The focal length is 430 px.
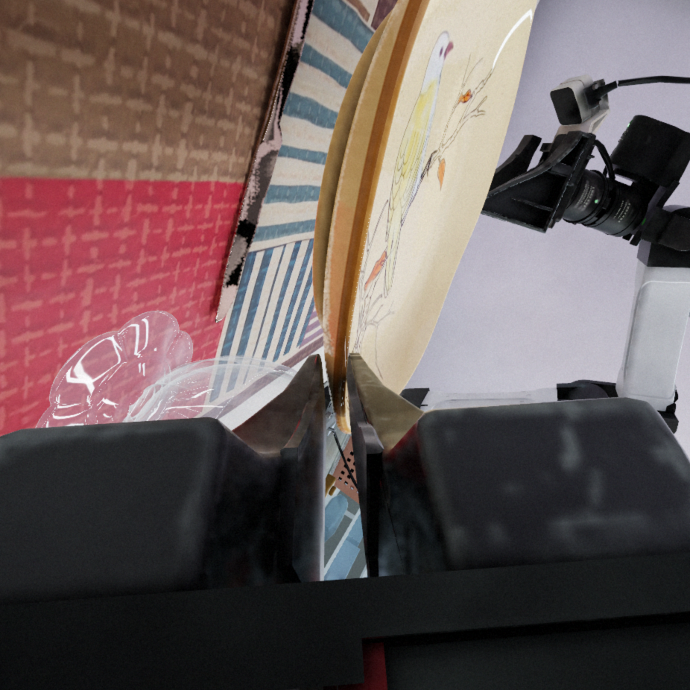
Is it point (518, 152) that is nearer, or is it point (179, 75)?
point (179, 75)

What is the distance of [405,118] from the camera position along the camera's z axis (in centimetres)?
14.5

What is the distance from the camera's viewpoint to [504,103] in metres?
0.225

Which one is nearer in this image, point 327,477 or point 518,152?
point 518,152

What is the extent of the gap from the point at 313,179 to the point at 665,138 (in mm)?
394

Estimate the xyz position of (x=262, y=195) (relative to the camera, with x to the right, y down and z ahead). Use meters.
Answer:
(-0.049, -0.089, 0.257)

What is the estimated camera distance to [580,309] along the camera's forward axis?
2.789ft

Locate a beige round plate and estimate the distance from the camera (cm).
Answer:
(387, 254), 18.5 cm

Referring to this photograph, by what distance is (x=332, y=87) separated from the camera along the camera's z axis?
27.5 cm

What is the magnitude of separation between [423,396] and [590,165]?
536 mm

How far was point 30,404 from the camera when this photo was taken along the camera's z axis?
186 millimetres

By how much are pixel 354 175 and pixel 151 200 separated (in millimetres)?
131

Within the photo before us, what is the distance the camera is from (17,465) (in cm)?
3.3

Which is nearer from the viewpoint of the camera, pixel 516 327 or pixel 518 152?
pixel 518 152

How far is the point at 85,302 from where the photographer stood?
18.6 centimetres

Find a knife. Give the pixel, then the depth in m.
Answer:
[287,77], 0.222 m

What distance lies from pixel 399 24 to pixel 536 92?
88.3cm

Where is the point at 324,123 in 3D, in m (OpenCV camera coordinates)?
(-0.013, -0.148, 0.286)

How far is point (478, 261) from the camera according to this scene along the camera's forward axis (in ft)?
2.955
